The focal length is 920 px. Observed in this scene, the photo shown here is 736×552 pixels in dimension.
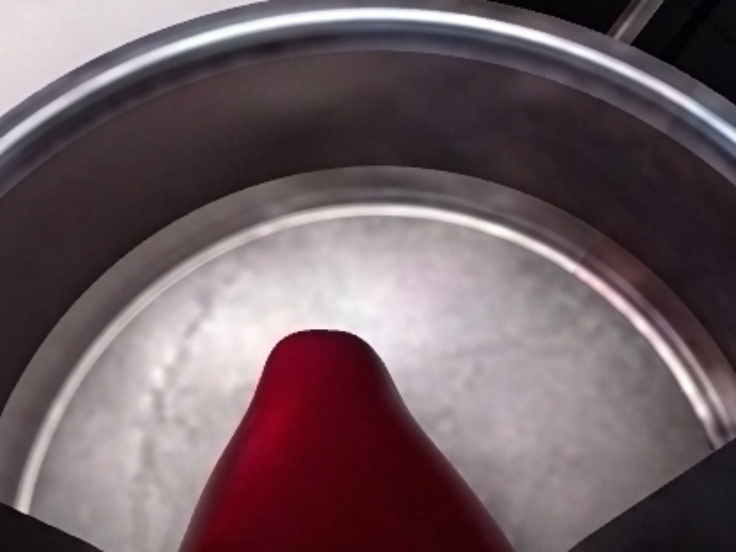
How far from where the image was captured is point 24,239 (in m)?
0.090

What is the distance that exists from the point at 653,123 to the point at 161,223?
2.12 inches

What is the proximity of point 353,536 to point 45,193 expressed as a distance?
0.147ft

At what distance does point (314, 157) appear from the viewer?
0.341 feet

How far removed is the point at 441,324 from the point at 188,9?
0.183 ft

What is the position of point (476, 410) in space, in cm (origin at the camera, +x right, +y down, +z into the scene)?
(1.2, 1.5, 10.3)

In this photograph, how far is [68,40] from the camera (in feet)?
0.408

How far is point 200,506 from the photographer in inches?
3.04

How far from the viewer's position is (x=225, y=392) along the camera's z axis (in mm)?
104

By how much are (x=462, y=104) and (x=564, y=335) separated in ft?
0.098

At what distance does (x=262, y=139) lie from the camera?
98mm

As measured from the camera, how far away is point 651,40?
0.117 metres

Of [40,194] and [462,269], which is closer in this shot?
[40,194]

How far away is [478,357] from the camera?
0.343ft

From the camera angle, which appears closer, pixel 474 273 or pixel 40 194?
pixel 40 194

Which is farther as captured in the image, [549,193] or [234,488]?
[549,193]

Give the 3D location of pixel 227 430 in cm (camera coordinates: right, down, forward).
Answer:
(-1.6, 1.7, 10.3)

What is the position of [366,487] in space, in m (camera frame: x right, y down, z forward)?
(0.000, 0.016, 0.071)

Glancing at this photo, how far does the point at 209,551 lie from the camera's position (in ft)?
0.225

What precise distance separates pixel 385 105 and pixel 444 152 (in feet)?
0.035
